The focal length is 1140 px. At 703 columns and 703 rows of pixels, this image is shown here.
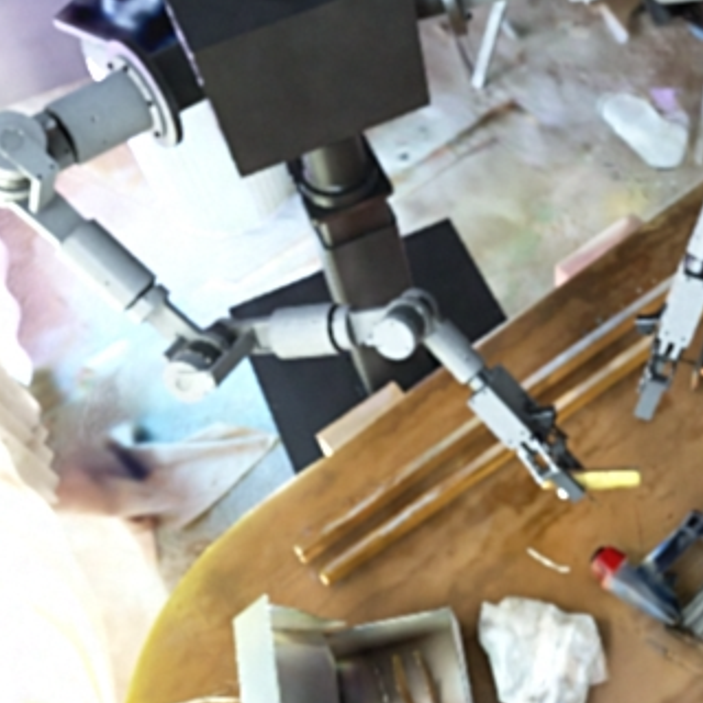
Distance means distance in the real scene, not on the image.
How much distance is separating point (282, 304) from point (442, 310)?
0.375m

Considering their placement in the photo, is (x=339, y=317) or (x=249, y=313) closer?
(x=339, y=317)

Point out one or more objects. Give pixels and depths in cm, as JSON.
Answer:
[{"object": "long wooden strip", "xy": [337, 532], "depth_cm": 184.2}]

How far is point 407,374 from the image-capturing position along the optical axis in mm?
2389

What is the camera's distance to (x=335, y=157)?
1.838 m

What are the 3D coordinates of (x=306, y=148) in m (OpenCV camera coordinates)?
(-0.067, -0.311, 1.759)

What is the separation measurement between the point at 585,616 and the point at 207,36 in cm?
99.0

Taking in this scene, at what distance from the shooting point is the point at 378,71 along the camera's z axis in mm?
1687

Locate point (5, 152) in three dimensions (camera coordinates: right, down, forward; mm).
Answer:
(-436, -253, 1505)

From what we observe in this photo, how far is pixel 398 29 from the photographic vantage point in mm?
1637

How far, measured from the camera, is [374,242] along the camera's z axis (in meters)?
2.010

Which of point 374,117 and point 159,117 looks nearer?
point 159,117

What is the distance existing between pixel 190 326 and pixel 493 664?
672mm

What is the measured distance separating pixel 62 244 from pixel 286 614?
23.30 inches

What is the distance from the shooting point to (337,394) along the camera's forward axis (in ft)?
8.226

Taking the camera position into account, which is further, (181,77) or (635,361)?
(635,361)

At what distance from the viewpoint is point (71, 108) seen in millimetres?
1579

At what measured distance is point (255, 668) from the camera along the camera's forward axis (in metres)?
1.493
